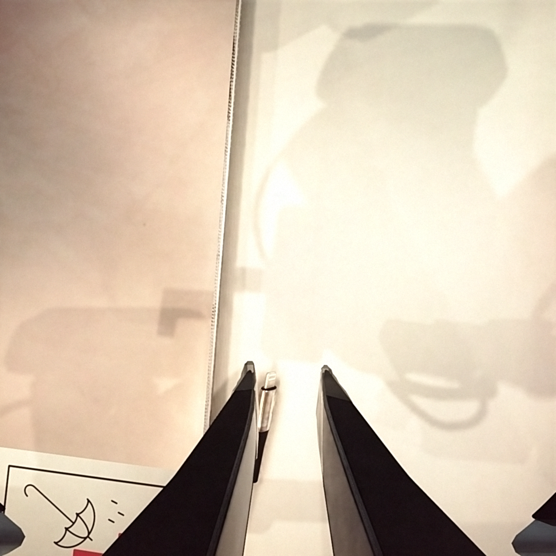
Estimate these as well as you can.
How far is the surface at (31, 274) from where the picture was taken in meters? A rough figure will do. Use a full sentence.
Seen from the camera, the surface at (31, 274) lies at a depth of 0.17 metres.
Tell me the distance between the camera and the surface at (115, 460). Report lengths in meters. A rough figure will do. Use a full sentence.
Along the camera's viewing axis, the surface at (115, 460) is 0.16 metres out.
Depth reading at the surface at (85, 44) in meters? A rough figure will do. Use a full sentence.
The estimated depth of the surface at (85, 44) from the camera is 0.17 metres.
